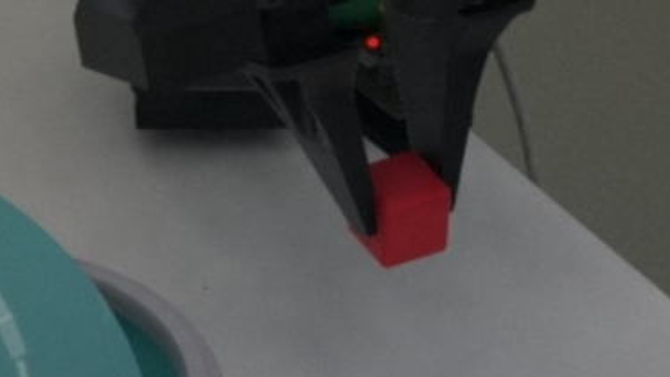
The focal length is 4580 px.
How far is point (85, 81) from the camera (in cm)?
167.6
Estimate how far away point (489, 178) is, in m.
1.642
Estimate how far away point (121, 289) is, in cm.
137.4
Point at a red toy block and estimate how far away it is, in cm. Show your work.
Position in the image: (419, 189)
Edge pixels: (383, 158), (415, 259)
Span in the image = √((415 - 383)² + (259 - 158)²) = 106 px
Real span ≈ 3.5 cm
Distance from the camera = focal length × real span / span in the image = 4580 × 3.5 / 106 = 151.2 cm
